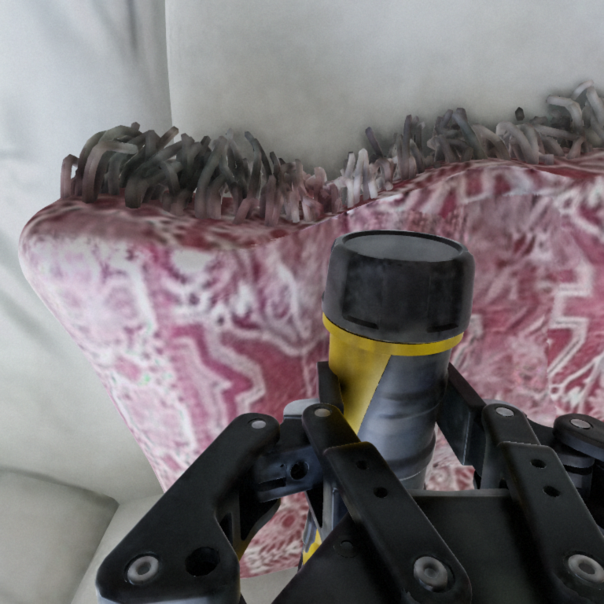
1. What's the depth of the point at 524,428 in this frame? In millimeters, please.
112 millimeters
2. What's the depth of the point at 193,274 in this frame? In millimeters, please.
195 millimeters
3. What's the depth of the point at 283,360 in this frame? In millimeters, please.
253 millimeters
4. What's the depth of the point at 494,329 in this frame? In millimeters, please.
291 millimeters
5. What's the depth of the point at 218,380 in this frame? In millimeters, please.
227 millimeters
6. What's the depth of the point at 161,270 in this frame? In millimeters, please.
194 millimeters
